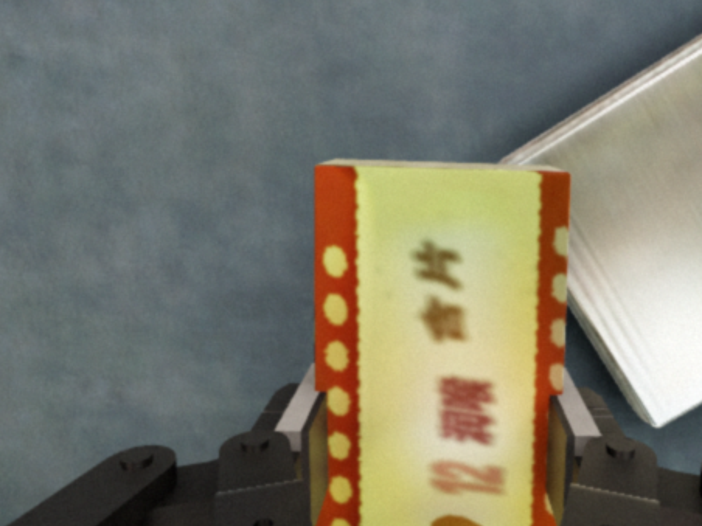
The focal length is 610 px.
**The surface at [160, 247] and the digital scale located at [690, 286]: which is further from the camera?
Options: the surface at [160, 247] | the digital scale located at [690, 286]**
the surface at [160, 247]

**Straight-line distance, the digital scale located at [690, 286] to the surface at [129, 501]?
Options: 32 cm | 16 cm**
16 cm

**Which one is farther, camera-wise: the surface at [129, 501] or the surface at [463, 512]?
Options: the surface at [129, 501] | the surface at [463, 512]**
the surface at [463, 512]

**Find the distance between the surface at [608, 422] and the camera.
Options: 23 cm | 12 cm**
12 cm

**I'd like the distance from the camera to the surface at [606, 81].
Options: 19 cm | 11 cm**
19 cm

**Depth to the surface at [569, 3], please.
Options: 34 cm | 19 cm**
19 cm

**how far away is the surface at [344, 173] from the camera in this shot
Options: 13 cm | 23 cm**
13 cm

